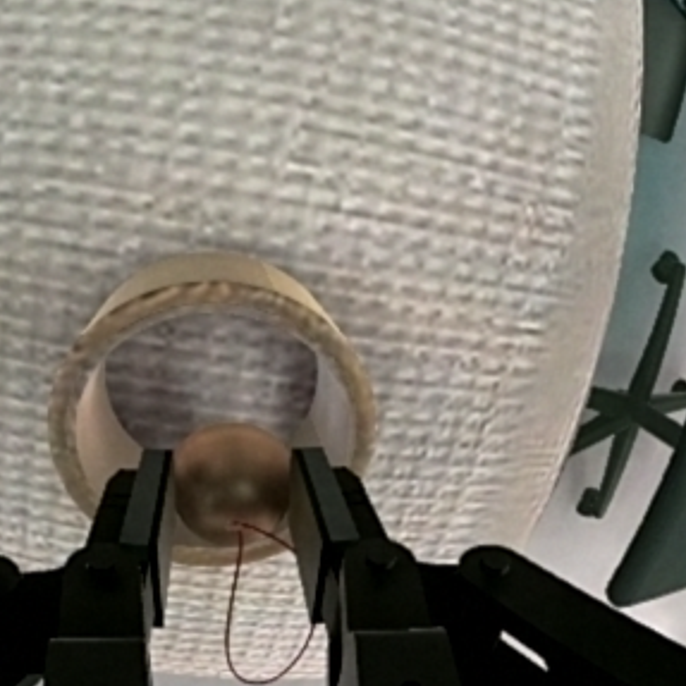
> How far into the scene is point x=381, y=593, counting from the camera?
7.8 cm.
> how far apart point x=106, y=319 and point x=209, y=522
5.6 cm.
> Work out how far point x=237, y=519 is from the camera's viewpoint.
11.5 cm.
